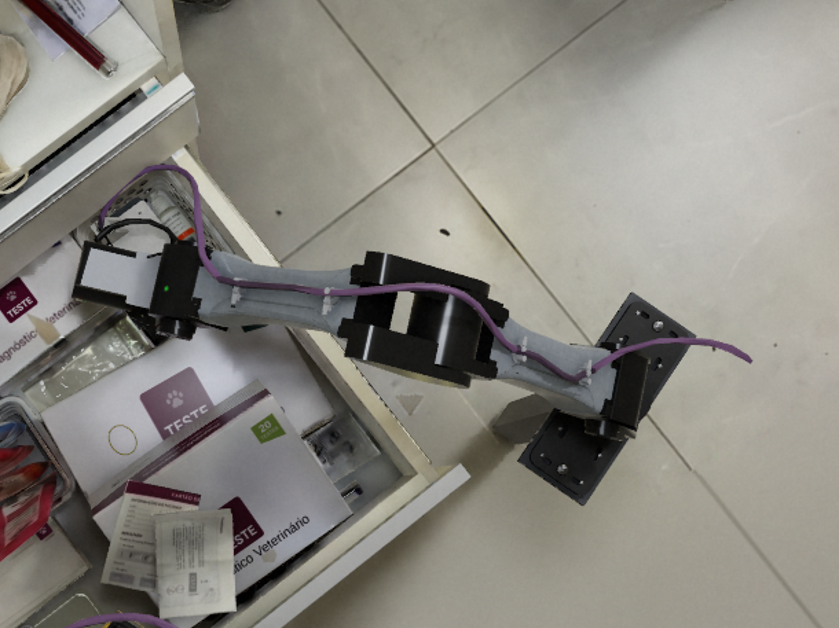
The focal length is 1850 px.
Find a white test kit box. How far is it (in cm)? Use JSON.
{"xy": [266, 492], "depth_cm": 182.4}
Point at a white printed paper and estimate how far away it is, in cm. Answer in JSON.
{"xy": [190, 547], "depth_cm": 181.3}
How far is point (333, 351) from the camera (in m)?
1.819
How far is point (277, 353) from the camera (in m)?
1.924
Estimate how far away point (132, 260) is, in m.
1.711
